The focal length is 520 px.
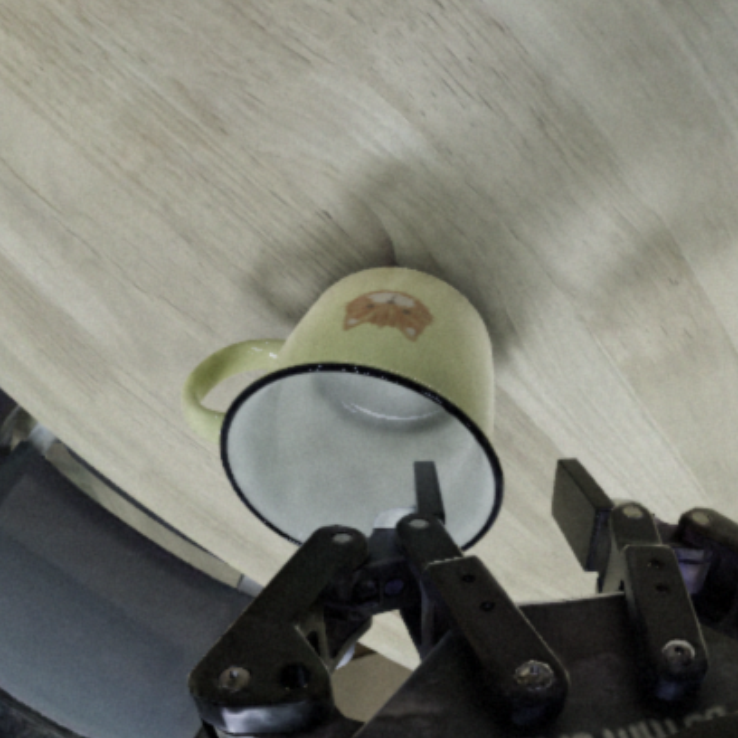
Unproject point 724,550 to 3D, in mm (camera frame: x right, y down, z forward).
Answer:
(85, 42, 99)

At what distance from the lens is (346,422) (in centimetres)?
24.3

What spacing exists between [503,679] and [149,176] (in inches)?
9.05

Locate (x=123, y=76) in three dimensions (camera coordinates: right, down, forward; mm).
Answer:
(-107, -127, 184)

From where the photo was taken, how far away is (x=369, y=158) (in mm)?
189

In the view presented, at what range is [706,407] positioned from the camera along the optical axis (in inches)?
8.46

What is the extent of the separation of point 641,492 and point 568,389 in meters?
0.09

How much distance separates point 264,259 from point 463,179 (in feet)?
0.30

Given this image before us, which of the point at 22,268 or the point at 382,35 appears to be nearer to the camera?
the point at 382,35

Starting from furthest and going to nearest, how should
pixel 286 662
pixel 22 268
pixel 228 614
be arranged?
1. pixel 228 614
2. pixel 22 268
3. pixel 286 662

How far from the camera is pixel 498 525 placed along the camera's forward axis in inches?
11.48

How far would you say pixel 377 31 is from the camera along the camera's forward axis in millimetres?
160

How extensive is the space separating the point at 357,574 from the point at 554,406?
15.6cm

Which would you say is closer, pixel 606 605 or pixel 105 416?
pixel 606 605

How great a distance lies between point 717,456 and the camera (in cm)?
22.9

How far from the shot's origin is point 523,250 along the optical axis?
0.20m

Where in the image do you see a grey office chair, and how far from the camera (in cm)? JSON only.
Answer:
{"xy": [56, 599], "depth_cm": 62.9}

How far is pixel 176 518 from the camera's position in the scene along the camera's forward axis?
0.36m
